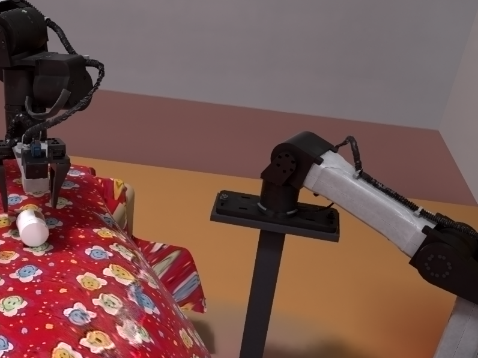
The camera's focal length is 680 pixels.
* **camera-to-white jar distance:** 39.1 inches.
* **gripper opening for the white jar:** 1.5 inches.
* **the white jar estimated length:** 2.3 inches.
